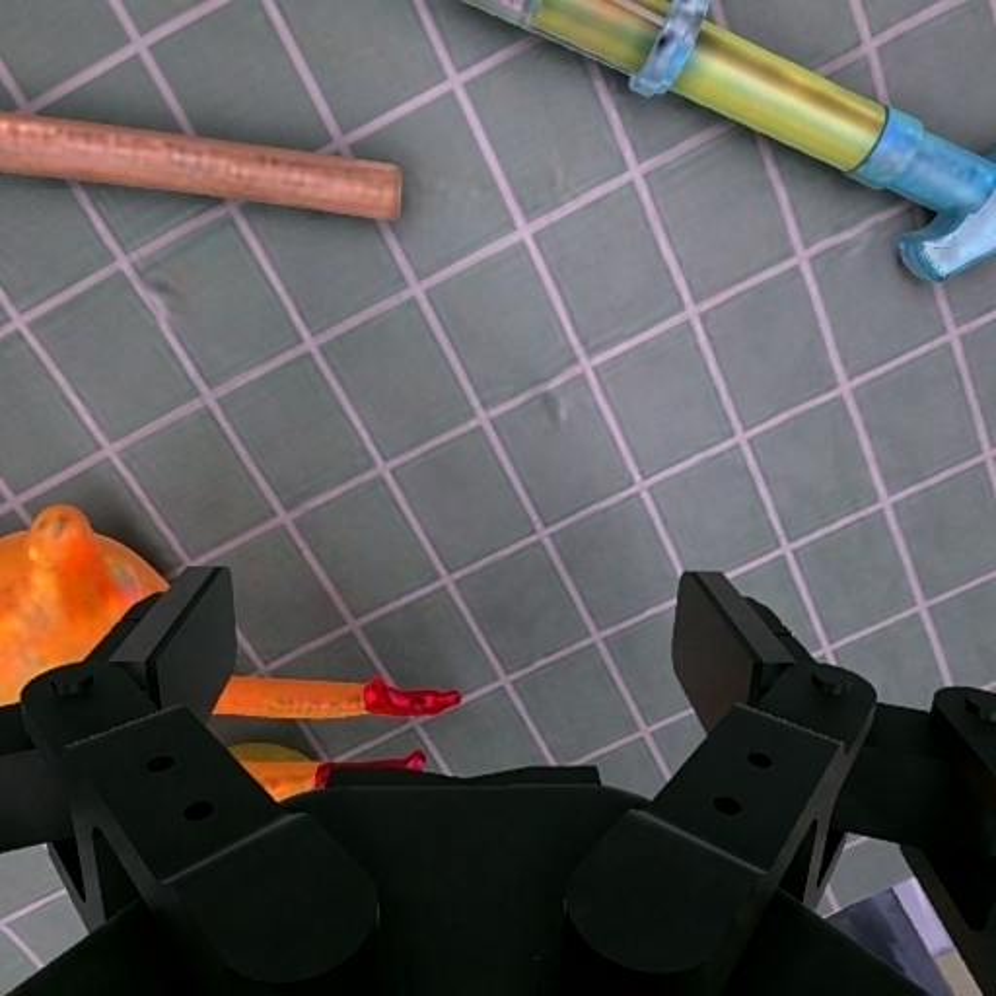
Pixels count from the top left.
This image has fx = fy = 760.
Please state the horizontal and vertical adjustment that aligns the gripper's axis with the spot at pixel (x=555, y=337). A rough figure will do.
Right: 3 centimeters and up: 4 centimeters
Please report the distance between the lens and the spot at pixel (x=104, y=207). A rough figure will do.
23 centimeters
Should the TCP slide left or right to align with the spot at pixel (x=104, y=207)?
Left
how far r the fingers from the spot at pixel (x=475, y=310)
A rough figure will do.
12 centimeters
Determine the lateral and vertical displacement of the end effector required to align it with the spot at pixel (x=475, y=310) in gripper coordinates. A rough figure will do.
Right: 1 centimeter and up: 5 centimeters
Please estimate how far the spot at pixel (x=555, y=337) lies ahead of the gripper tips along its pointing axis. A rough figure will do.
11 centimeters
